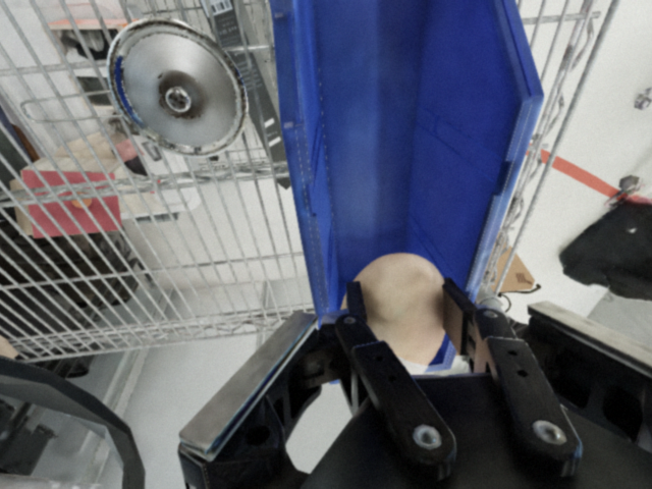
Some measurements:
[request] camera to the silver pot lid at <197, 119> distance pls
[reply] About 25.2 cm.
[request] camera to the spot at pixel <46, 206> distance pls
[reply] About 50.8 cm.
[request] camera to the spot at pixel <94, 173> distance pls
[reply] About 55.8 cm.
